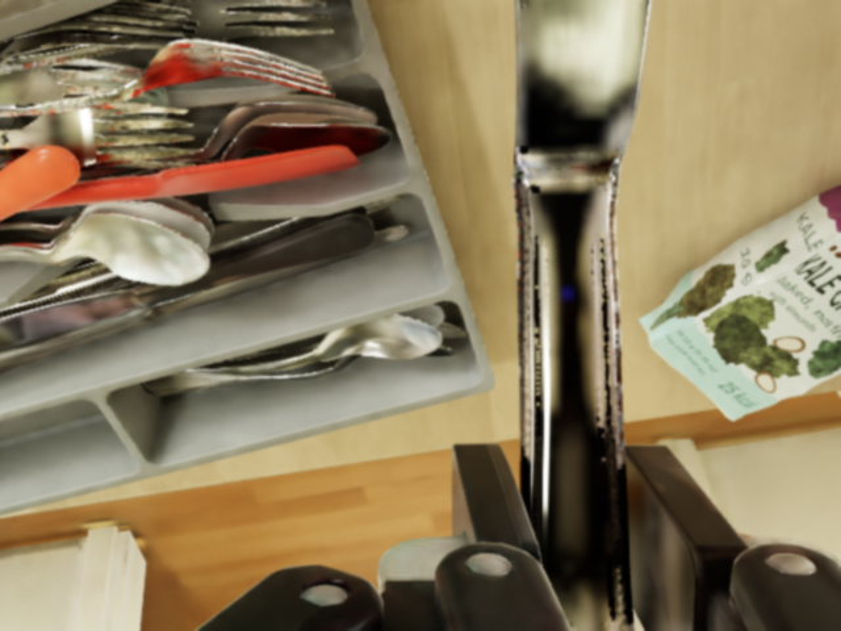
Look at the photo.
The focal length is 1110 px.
[INFO] measured fingertip distance to the orange utensil located at (54, 172): 34.0 cm.
[INFO] TCP approach offset of the snack packet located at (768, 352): 36.8 cm.
[INFO] fingers to the fork located at (79, 132) forward along the gripper's pointing direction: 32.1 cm.
[INFO] fingertip move to the red utensil located at (166, 188) (L/R, U/D, F/B): Left 10.5 cm / up 0.1 cm / forward 31.1 cm.
